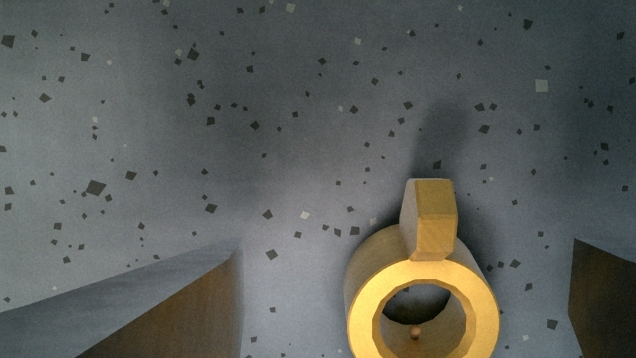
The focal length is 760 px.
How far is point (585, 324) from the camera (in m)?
0.09
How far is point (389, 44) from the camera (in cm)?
11.4
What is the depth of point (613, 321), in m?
0.08
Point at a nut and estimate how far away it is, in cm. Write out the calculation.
Position in the image: (464, 316)
Endpoints: (346, 268), (479, 268)
Apparent size = 479 - 346 = 133 px
Physical size ~ 2.1 cm
Depth = focal length * physical size / apparent size = 760 * 2.1 / 133 = 12.0 cm
